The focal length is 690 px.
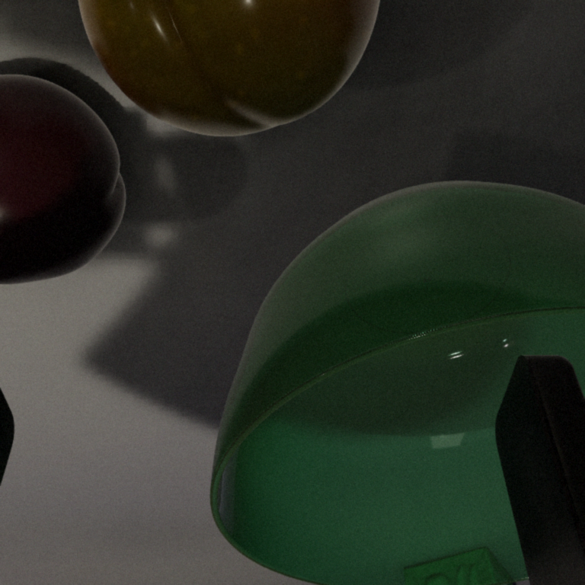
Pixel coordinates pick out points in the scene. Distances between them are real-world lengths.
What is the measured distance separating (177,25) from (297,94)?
25 millimetres

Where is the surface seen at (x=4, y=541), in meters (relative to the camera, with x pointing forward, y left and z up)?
(0.372, 0.156, -0.135)

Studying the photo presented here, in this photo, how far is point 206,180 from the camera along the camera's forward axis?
0.211 metres

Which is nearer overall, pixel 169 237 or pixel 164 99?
pixel 164 99

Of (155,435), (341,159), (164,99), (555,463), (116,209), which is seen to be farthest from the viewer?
(155,435)

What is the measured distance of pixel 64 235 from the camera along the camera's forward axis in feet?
0.544

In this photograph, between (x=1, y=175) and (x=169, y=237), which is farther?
(x=169, y=237)

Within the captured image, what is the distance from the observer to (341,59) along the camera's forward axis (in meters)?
0.128

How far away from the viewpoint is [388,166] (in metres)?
0.211

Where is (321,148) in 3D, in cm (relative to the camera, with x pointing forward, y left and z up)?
(20.5, -0.9, 4.3)

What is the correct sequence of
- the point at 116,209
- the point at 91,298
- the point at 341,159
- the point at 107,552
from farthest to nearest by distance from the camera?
the point at 107,552, the point at 91,298, the point at 341,159, the point at 116,209

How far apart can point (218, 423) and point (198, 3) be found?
217 mm

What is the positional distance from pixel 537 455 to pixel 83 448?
25.7cm

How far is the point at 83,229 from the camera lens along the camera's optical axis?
0.554 feet

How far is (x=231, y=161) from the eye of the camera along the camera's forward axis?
0.677ft

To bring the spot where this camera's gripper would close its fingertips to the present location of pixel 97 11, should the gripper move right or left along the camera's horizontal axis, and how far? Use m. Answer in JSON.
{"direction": "left", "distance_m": 0.029}

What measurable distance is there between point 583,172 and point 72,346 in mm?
190

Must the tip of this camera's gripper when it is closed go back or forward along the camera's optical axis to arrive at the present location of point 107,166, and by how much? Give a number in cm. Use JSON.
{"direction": "forward", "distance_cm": 5.4}

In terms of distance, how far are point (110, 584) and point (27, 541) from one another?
0.233 feet

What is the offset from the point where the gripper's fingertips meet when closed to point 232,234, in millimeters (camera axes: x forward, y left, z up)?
(108, 13, 27)

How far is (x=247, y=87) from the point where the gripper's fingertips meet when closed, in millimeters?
46

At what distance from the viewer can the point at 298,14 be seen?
11.6 centimetres

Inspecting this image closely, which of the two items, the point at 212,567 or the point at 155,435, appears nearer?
the point at 155,435

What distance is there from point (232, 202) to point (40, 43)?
0.071 meters

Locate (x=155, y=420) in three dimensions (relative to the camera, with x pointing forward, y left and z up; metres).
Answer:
(0.299, 0.060, -0.056)

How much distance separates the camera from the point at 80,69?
183 mm

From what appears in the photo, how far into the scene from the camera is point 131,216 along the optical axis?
0.219 meters
